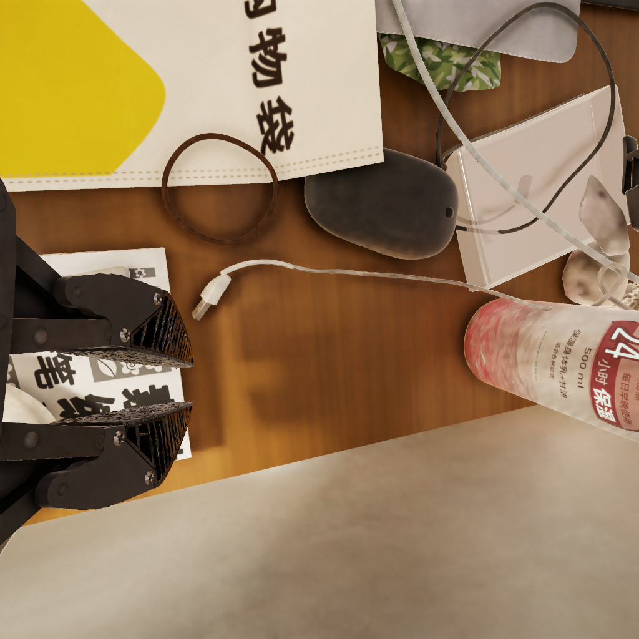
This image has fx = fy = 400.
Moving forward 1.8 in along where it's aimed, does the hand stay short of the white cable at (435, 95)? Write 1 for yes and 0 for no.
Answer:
0
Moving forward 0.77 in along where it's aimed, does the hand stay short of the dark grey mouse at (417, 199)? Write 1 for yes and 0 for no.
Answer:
1
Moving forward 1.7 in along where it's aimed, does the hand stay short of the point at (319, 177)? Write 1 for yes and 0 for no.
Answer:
0
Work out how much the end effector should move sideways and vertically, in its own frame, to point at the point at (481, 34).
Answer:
right 6.4 in; up 8.0 in
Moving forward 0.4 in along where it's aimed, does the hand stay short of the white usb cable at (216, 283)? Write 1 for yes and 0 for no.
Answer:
1
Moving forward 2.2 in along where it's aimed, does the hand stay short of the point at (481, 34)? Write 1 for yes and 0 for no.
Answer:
0
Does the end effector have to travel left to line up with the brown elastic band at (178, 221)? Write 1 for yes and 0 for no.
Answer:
1
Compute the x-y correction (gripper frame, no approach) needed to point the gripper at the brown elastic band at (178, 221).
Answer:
left 0.5 in; up 3.6 in
